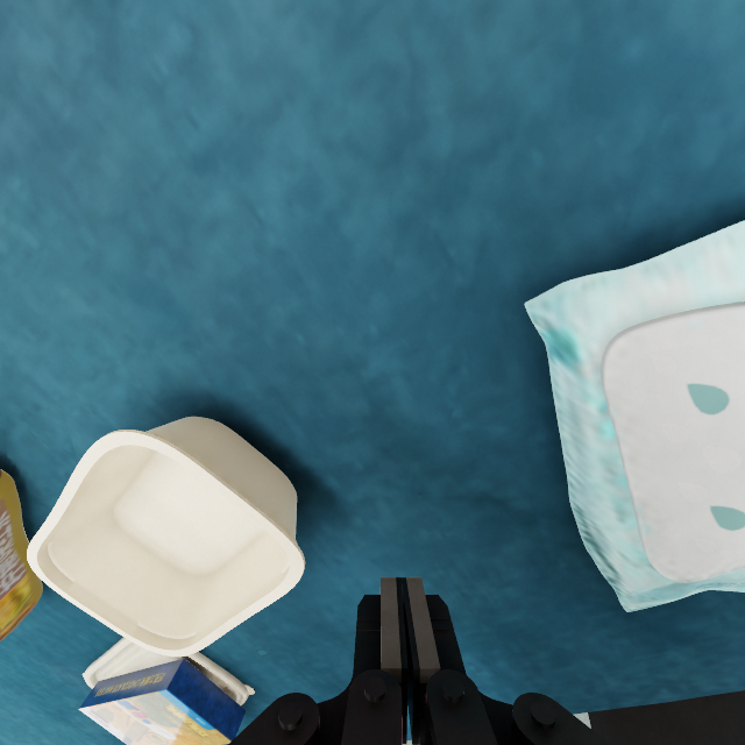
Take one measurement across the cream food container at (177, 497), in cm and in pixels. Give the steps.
Actual size ≈ 12.9 cm
Edge pixels: (76, 466), (276, 599)
Size in the image = √((276 - 76)² + (599 - 466)²) = 240 px
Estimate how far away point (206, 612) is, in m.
0.285
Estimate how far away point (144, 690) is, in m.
0.375
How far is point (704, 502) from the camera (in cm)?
16.9
